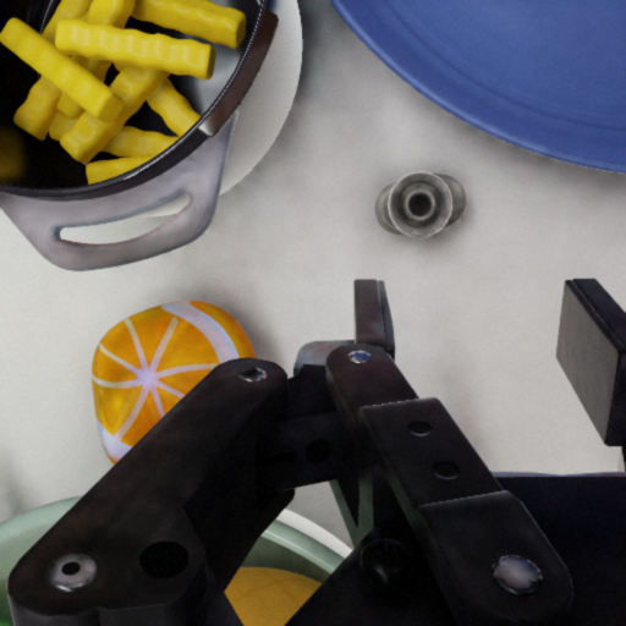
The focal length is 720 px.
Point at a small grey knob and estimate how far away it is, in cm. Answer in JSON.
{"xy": [412, 199], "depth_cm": 23.5}
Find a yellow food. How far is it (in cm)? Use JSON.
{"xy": [61, 70], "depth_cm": 22.8}
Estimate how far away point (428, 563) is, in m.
0.082
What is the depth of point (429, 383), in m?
0.250
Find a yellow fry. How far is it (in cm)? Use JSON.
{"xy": [115, 39], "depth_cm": 22.3}
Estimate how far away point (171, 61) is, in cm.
22.2
